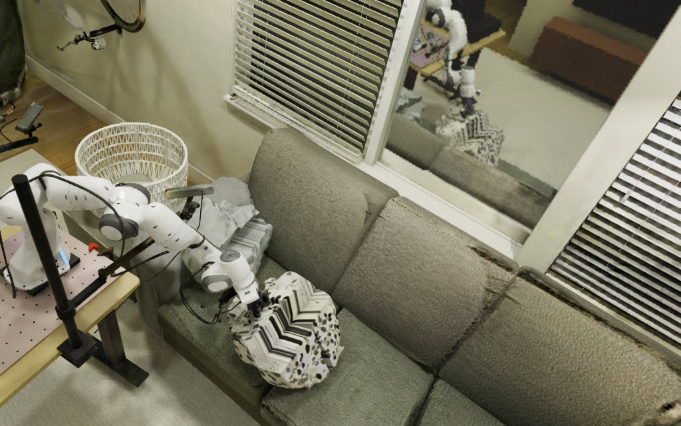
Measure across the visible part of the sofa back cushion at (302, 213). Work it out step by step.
Actual size ≈ 60.6 cm
Opposite edges: (275, 260), (337, 156)
Apparent size = √((337 − 275)² + (260 − 156)²) = 121 px
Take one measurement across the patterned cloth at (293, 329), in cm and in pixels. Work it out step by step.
Actual size ≈ 42.6 cm
Opposite edges: (252, 365), (331, 298)
Apparent size = √((331 − 252)² + (365 − 298)²) = 104 px
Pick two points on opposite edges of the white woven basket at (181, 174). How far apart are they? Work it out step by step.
Actual size ≈ 53.5 cm
Opposite edges: (85, 137), (187, 177)
Apparent size = √((187 − 85)² + (177 − 137)²) = 110 px
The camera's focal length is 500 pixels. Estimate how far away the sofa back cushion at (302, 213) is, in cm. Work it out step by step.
Distance = focal length × actual size ÷ apparent size = 500 × 60.6 ÷ 121 = 250.4 cm
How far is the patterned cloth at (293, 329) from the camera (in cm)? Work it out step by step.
Distance = focal length × actual size ÷ apparent size = 500 × 42.6 ÷ 104 = 204.8 cm
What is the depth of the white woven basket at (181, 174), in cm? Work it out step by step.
Distance = focal length × actual size ÷ apparent size = 500 × 53.5 ÷ 110 = 243.2 cm
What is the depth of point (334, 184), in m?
2.31
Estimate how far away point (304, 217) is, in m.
2.37
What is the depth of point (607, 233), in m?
1.97
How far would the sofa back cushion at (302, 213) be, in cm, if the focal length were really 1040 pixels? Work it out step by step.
Distance = focal length × actual size ÷ apparent size = 1040 × 60.6 ÷ 121 = 520.9 cm
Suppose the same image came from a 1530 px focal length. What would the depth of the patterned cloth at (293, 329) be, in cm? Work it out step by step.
Distance = focal length × actual size ÷ apparent size = 1530 × 42.6 ÷ 104 = 626.7 cm
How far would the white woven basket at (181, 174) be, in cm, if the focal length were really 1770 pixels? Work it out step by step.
Distance = focal length × actual size ÷ apparent size = 1770 × 53.5 ÷ 110 = 860.9 cm
